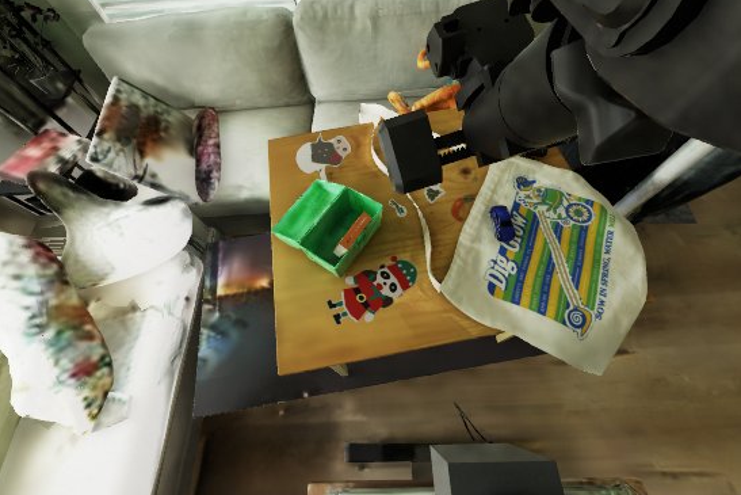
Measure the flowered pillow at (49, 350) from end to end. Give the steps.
Real size ~ 66.8 cm
Edge pixels: (2, 232), (84, 436)
Apparent size = sqrt((84 - 2)**2 + (436 - 232)**2) = 220 px
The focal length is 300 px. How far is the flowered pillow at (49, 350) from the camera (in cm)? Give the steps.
Distance from the camera = focal length * real size / apparent size = 300 * 66.8 / 220 = 91.1 cm
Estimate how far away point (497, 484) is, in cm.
38.5
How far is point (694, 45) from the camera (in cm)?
7.9
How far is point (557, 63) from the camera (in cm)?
13.3
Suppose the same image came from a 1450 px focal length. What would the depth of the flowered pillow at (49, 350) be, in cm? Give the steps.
Distance from the camera = focal length * real size / apparent size = 1450 * 66.8 / 220 = 440.3 cm
